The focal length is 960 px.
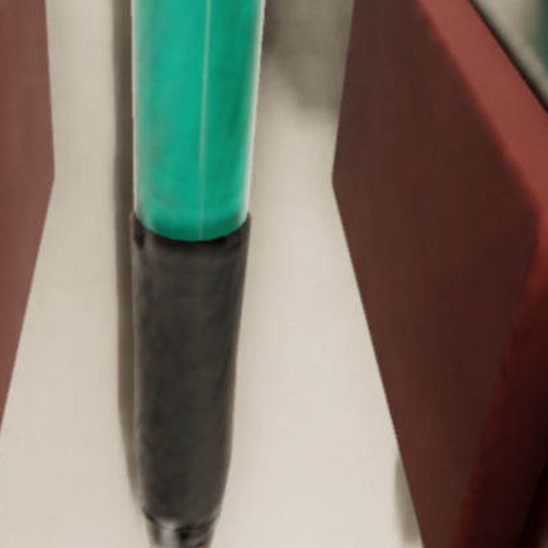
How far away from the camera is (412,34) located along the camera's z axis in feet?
0.18

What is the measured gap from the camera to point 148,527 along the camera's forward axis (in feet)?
0.35

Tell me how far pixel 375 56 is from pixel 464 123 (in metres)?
0.02

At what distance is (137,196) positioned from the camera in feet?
0.27

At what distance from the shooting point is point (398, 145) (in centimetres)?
5.9

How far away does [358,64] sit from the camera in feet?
0.23

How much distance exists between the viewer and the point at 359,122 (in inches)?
2.78

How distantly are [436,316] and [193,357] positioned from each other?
0.138ft

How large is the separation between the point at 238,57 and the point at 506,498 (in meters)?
0.04

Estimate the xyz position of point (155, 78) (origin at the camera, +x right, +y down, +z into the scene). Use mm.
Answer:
(-9, -15, 73)

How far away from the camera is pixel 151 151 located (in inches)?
3.05

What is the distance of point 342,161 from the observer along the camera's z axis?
7.7 centimetres

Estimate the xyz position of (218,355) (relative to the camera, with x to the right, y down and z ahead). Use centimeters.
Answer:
(-0.5, 0.8, 9.0)

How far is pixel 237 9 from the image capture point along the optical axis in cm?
7.0

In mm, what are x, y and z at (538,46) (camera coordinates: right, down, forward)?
(13, -11, 48)

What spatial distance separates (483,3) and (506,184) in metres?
0.02
